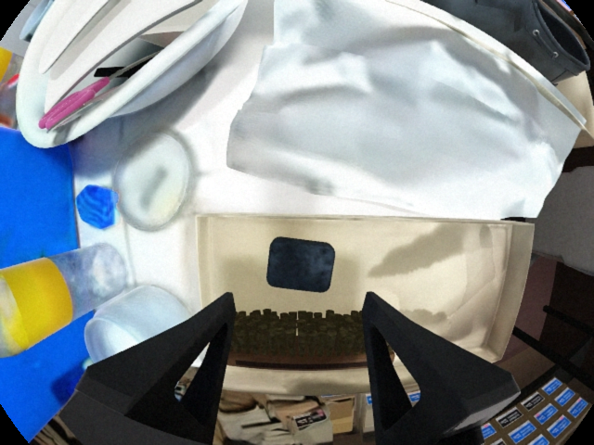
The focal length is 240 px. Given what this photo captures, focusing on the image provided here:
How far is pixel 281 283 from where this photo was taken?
0.174m

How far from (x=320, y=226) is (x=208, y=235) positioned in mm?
93

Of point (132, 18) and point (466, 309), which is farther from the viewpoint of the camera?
point (466, 309)

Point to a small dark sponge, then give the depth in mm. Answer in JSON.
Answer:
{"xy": [292, 257], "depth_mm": 172}

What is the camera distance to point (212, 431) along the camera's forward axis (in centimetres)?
6.8

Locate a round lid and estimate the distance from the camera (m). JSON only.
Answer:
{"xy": [148, 177], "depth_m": 0.194}

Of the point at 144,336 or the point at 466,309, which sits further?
the point at 466,309

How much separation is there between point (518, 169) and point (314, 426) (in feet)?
3.292

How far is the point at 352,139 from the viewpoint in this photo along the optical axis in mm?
146

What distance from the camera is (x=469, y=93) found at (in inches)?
4.43

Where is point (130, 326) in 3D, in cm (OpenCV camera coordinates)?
(-12.4, 7.8, 13.7)

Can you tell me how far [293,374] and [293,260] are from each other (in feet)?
0.423

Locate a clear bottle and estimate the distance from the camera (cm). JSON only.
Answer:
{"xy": [100, 268], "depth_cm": 16.3}

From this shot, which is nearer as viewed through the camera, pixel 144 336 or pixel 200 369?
pixel 200 369

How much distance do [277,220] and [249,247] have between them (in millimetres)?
34

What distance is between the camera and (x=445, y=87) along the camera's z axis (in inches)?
4.52

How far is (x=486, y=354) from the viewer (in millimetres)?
192

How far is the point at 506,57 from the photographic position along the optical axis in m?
0.084

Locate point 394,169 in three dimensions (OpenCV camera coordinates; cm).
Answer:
(6.7, -3.7, 15.3)

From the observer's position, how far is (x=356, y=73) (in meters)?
0.121
